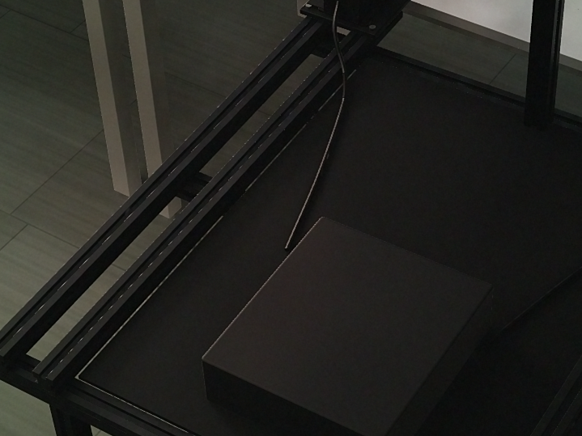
Give me the depth of the wire located at column 318, row 177. Report lengths in centimetres. 204 centimetres
Check whether the distance from the camera to the spot at column 244, row 187 is below 90 centimetres. no
The spot at column 405, row 268 is how far from the camera? Report lengths in centimetres. 184 centimetres
For the log: distance between the wire located at column 318, row 177 and the spot at column 405, row 268? Report lengths in centimetres. 25 centimetres
The spot at column 231, row 427 vs the spot at column 570, row 123: is the first one nearer the camera? yes
